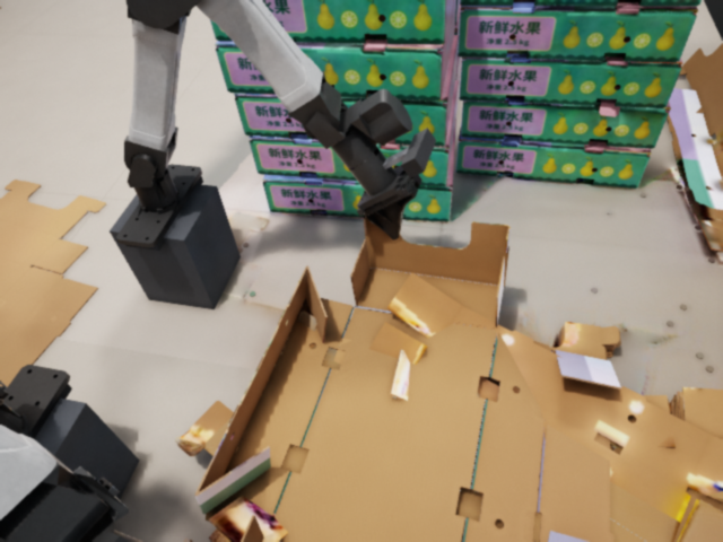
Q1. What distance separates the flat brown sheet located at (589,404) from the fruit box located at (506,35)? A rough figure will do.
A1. 26 inches

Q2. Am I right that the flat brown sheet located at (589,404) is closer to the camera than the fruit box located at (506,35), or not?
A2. yes

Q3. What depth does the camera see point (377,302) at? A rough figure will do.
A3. 37 inches

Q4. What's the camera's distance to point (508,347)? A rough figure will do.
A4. 34 inches

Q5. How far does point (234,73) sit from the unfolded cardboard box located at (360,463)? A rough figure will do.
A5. 28 inches

